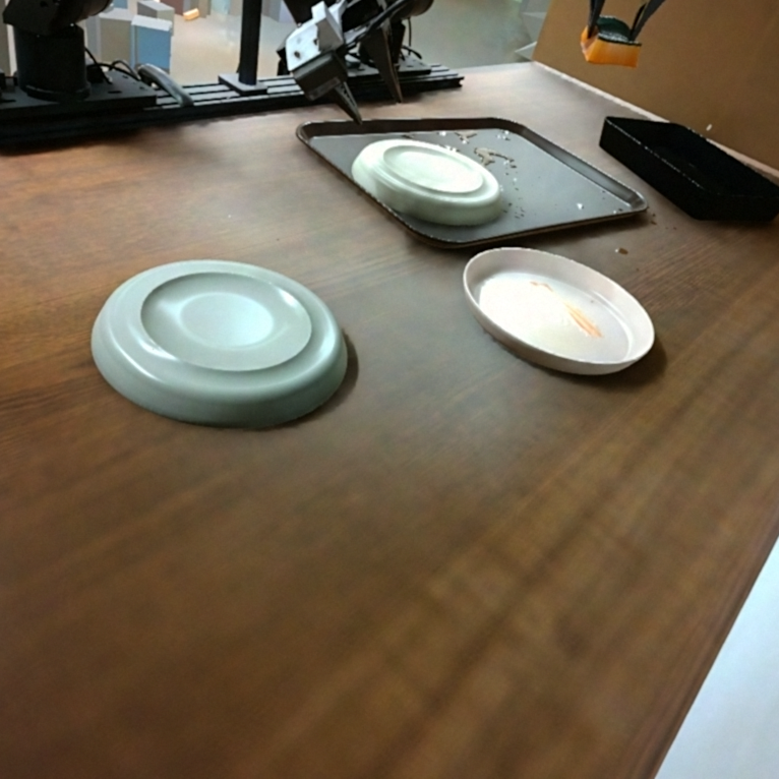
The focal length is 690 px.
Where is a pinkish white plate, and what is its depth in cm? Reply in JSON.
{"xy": [553, 318], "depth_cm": 65.8}
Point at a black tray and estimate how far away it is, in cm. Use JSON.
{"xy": [655, 156], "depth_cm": 100.6}
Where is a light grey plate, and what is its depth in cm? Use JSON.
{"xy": [225, 342], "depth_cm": 48.7}
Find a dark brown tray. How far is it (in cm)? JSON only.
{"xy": [523, 161], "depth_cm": 97.4}
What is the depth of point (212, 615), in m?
0.35
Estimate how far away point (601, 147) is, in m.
1.11
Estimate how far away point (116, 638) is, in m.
0.33
